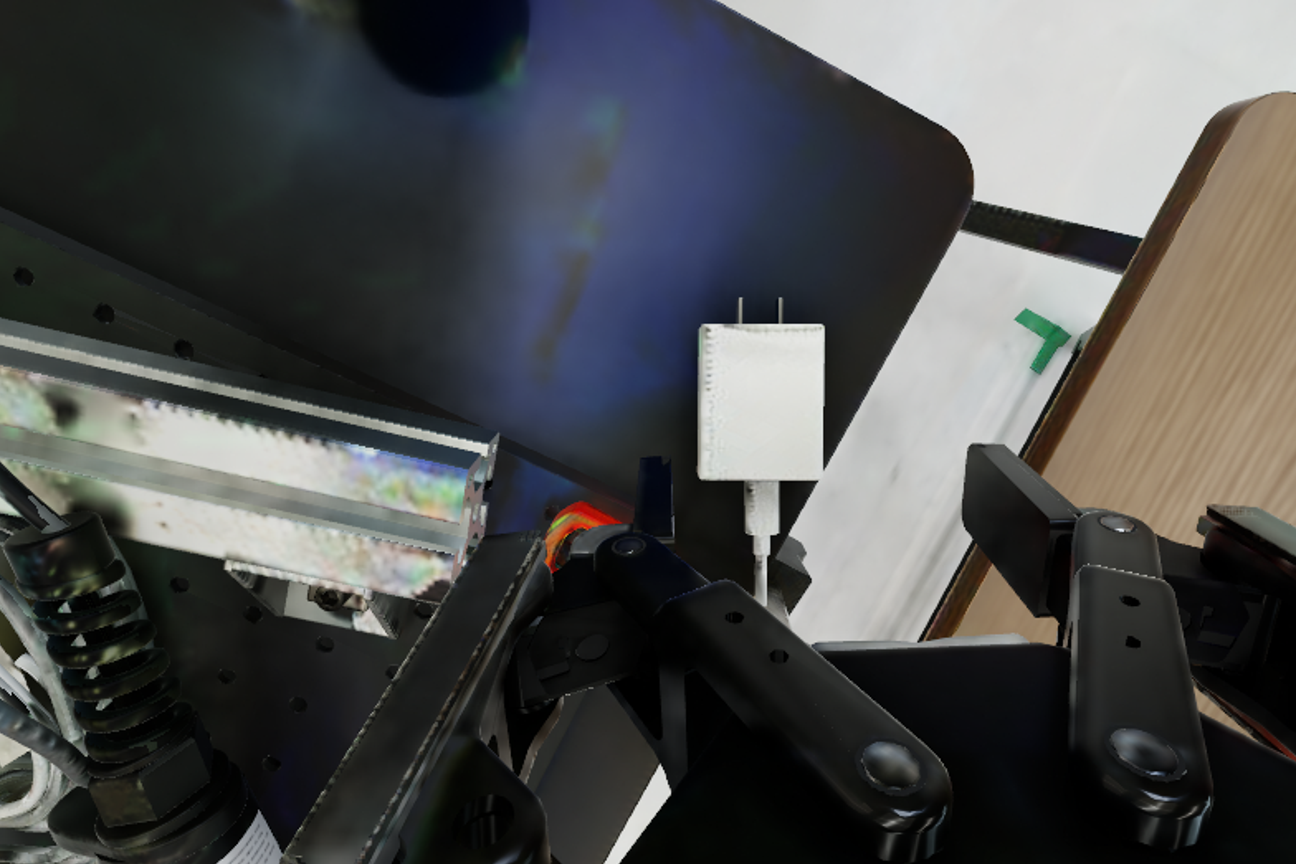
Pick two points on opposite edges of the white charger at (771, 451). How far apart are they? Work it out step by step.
True size: about 3.8 cm
Edge pixels: (697, 450), (823, 452)
Apparent size = sqrt((823 - 697)^2 + (452 - 450)^2) = 126 px
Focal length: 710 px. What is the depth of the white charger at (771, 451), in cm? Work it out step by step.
Distance from the camera = focal length * true size / apparent size = 710 * 3.8 / 126 = 21.4 cm
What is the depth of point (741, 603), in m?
0.095
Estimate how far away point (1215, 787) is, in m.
0.074
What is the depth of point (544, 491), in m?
0.232
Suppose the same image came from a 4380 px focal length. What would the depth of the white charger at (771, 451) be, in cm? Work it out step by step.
Distance from the camera = focal length * true size / apparent size = 4380 * 3.8 / 126 = 132.1 cm
